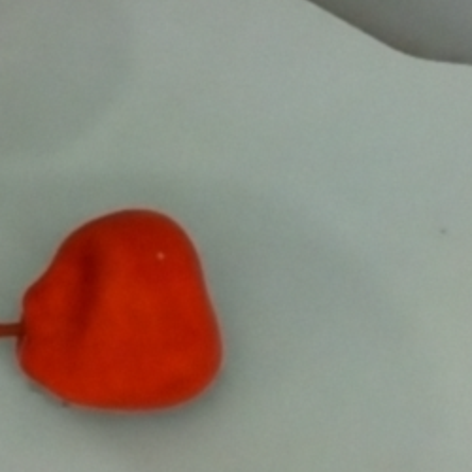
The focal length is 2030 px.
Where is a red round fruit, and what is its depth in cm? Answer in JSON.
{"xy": [106, 301], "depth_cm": 79.8}
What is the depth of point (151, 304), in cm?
79.6
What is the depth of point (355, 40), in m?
0.975
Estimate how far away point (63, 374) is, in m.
0.815
